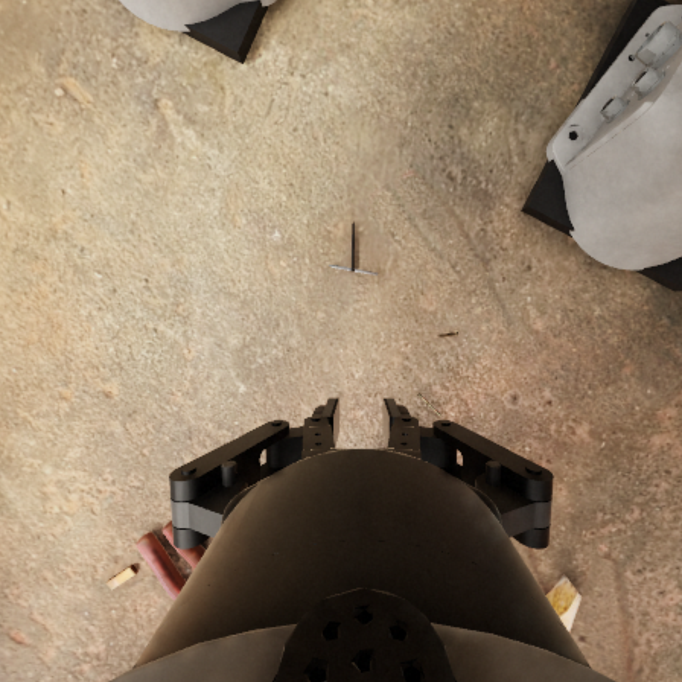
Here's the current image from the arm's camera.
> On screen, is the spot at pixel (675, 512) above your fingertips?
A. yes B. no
B
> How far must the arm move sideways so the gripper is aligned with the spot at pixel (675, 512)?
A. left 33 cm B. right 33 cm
B
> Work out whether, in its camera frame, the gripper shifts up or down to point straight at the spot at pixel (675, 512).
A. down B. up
A
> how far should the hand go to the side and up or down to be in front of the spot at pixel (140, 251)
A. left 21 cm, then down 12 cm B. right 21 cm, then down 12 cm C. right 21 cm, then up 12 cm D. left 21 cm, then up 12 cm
D
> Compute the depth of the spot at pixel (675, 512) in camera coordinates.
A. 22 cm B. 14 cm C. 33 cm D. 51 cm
C
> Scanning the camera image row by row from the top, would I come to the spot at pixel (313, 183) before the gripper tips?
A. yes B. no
A
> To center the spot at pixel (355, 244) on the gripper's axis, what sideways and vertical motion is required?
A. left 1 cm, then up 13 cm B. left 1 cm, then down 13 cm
A
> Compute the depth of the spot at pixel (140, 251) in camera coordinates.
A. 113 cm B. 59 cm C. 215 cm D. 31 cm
D
